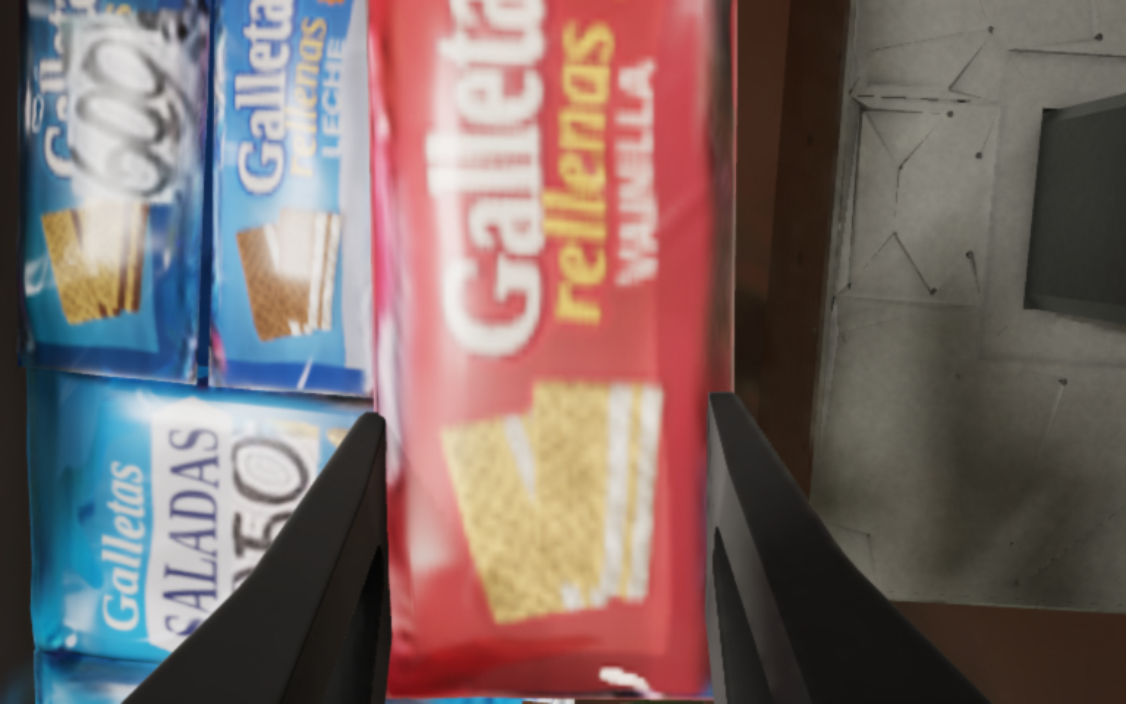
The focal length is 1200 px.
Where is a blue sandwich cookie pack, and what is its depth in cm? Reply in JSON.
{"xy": [123, 154], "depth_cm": 26.2}
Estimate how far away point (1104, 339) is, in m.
0.741
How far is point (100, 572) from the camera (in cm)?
28.1
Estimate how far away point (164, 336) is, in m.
0.269
